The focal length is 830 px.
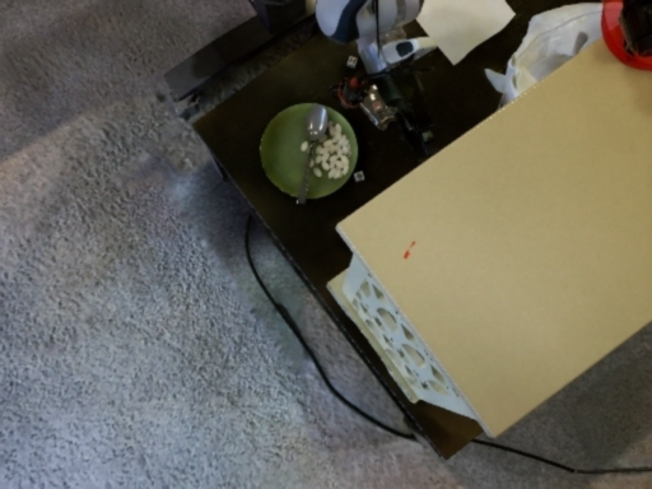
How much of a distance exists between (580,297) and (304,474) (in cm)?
120.7

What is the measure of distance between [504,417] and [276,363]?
3.814 feet

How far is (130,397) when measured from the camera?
1.92 metres

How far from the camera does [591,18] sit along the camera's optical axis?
131.1 centimetres

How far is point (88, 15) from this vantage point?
204.7cm

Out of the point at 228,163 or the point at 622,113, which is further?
the point at 228,163

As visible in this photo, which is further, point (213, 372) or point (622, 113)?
point (213, 372)

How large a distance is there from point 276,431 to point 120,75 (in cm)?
93.2

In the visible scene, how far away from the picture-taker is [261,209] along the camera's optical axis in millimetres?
1584

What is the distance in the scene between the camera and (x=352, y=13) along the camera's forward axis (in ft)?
4.26

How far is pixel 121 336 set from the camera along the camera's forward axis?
1934 mm

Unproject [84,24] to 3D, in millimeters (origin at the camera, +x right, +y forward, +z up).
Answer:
(-593, 2044, 540)

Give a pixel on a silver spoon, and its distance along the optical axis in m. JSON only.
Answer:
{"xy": [318, 119], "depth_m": 1.596}

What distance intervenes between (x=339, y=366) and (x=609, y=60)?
1.20 metres

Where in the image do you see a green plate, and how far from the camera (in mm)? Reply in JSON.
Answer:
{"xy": [283, 131], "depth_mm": 1603}

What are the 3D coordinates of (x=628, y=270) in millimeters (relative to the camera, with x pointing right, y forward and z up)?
(301, 827, -26)

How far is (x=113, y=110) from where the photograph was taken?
2012 millimetres

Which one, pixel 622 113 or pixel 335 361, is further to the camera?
pixel 335 361

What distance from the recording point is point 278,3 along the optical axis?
3.797 ft
